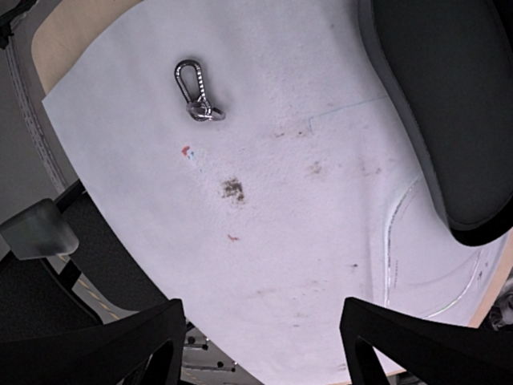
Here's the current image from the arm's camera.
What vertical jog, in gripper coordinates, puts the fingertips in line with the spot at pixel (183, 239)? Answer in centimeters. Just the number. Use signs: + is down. 3.9
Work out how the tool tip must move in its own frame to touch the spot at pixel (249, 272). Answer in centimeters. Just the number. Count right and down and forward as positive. -1.0, 8.0, 17.8
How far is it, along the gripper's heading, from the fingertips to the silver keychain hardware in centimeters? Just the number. 11.5
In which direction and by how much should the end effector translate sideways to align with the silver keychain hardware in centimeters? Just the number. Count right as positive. -3.1
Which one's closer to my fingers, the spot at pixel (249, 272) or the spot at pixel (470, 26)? spot at pixel (249, 272)
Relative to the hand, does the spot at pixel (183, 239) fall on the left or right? left
